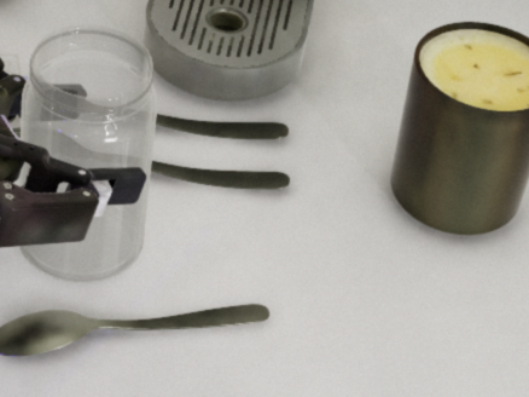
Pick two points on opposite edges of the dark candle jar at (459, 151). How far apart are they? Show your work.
True size ≈ 13.0 cm
Edge pixels: (434, 228), (501, 26)
Apparent size = √((501 - 434)² + (228 - 26)²) = 213 px
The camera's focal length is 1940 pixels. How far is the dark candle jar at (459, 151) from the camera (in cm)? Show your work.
Distance from the camera = focal length · true size / apparent size = 1940 · 13.0 / 213 = 118.4 cm
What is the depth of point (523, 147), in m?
1.15
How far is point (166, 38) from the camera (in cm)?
125.6
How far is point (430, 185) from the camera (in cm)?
117.0
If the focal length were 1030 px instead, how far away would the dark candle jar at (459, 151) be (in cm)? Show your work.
Distance from the camera = focal length · true size / apparent size = 1030 · 13.0 / 213 = 62.9 cm
